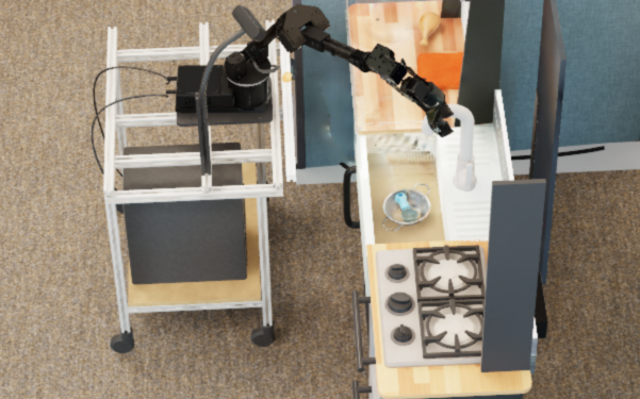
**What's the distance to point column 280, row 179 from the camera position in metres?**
The distance between the lens and point column 280, row 179 is 4.52 meters.

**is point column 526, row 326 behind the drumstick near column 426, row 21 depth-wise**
nope

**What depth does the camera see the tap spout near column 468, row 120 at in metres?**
From where the picture was taken, the tap spout near column 468, row 120 is about 4.36 meters away.

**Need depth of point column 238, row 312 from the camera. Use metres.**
Point column 238, row 312 sits 4.97 meters from the camera.

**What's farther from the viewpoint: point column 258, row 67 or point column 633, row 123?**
As for point column 258, row 67 and point column 633, row 123, the farther away is point column 633, row 123.

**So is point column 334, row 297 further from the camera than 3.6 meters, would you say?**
yep

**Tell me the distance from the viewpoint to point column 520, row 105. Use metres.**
The distance from the camera to point column 520, row 105 is 5.19 meters.

